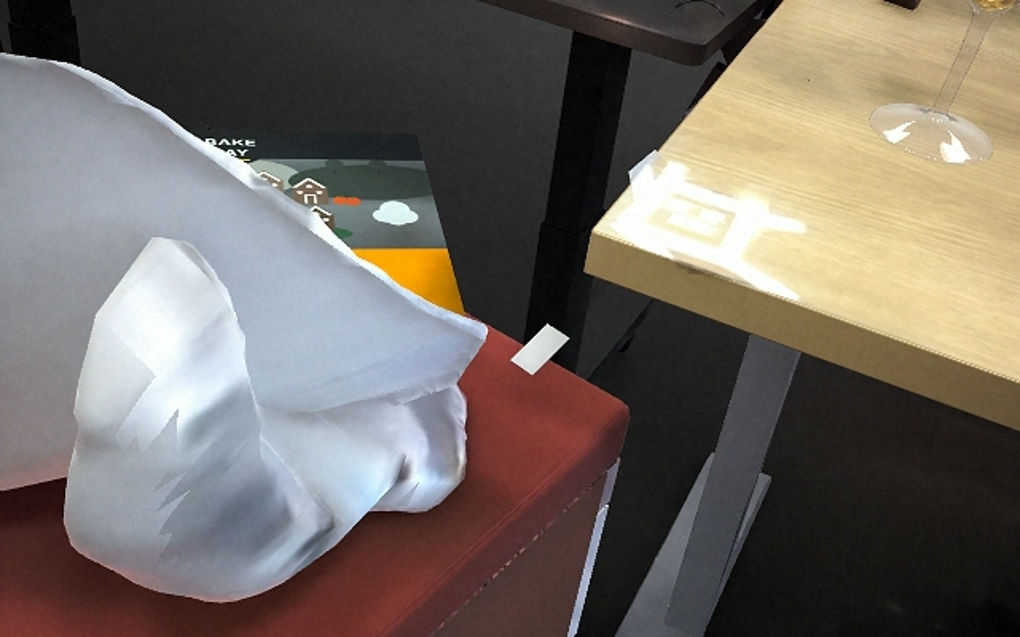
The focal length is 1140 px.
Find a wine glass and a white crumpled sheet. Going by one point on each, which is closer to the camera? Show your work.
Wine glass: at (944, 134), depth ≈ 72.4 cm
White crumpled sheet: at (117, 316), depth ≈ 40.8 cm
Comparison: 40.8 < 72.4
Closer to the camera: white crumpled sheet
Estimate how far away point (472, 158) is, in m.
2.169
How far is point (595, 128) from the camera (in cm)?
121.6
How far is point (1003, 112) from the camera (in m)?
0.788
